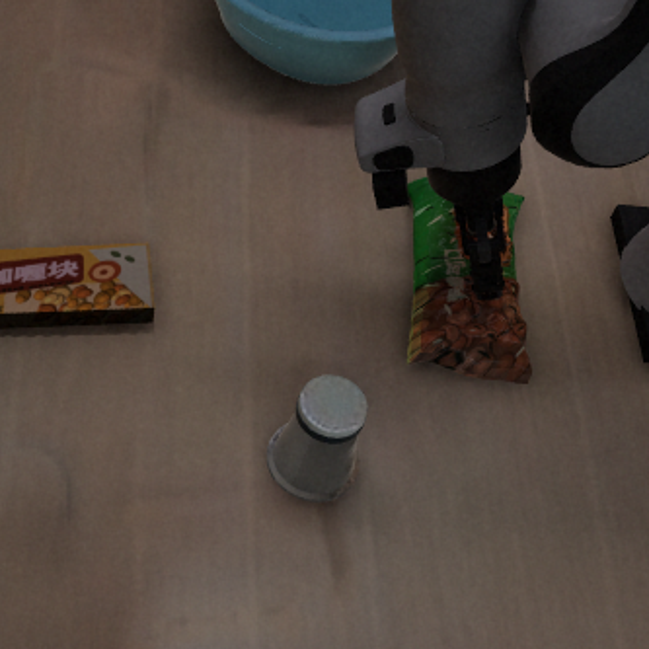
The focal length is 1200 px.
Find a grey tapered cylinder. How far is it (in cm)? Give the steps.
Pixel: (312, 468)
Endpoints: (269, 444), (356, 477)
Apparent size = sqrt((356 - 269)^2 + (477 - 444)^2) = 93 px
Physical size: about 7.4 cm
Depth = focal length * physical size / apparent size = 1200 * 7.4 / 93 = 95.5 cm
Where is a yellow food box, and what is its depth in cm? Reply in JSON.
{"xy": [30, 275], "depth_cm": 100.1}
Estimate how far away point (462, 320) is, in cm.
103.1
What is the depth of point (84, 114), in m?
1.145
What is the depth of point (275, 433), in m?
0.965
